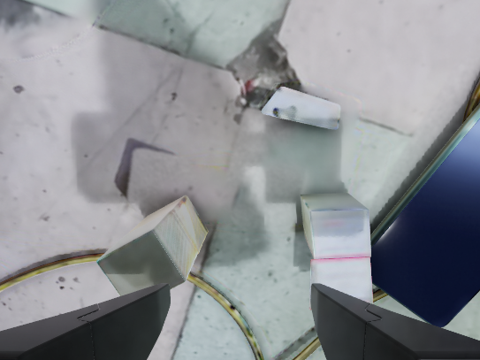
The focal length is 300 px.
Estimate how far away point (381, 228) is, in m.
0.22
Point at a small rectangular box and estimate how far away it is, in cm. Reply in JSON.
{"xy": [159, 256], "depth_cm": 15.9}
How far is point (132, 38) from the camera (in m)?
0.21
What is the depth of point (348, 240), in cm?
19.3
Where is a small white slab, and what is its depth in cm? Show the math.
Position in the image: (320, 116)
Edges: (269, 99), (340, 115)
Size in the image = √((340 − 269)² + (115 − 99)²) = 73 px
Real size ≈ 4.9 cm
Distance from the camera = focal length × real size ÷ size in the image = 300 × 4.9 ÷ 73 = 20.1 cm
